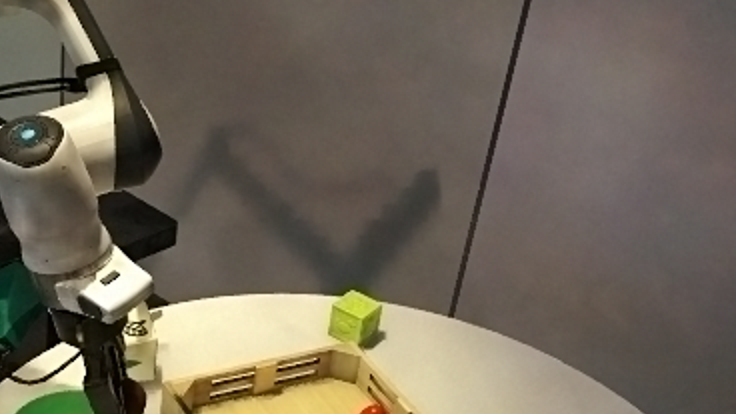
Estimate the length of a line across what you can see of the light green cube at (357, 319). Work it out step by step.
Actual span ≈ 7.0 cm
Endpoints: (332, 311), (377, 326)
Apparent span = √((377 - 332)² + (326 - 311)²) = 47 px
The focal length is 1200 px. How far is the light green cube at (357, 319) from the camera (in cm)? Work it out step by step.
Depth = focal length × actual span / apparent span = 1200 × 7.0 / 47 = 178.7 cm
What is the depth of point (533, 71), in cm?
214.6
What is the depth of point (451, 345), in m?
1.75
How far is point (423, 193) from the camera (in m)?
2.41
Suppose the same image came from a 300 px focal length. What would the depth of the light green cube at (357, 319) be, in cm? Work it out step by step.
Depth = focal length × actual span / apparent span = 300 × 7.0 / 47 = 44.7 cm
